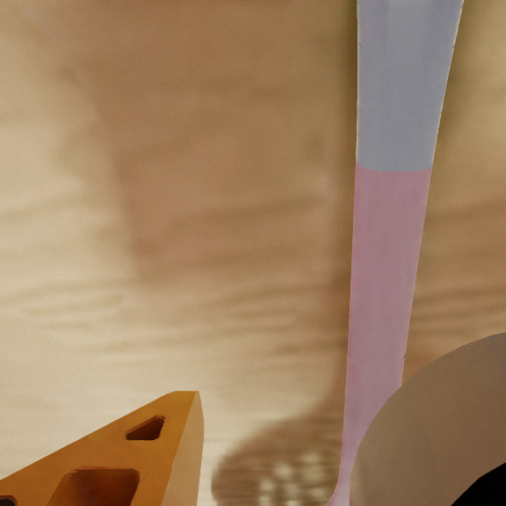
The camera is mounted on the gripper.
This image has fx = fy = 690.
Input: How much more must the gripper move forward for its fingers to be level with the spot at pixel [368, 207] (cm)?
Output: 3.9cm.
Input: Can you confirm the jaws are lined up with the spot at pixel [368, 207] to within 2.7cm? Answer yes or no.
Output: Yes.
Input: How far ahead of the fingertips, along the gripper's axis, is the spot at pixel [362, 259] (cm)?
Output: 3.7cm.
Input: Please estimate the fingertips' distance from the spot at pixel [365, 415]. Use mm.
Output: 52mm.
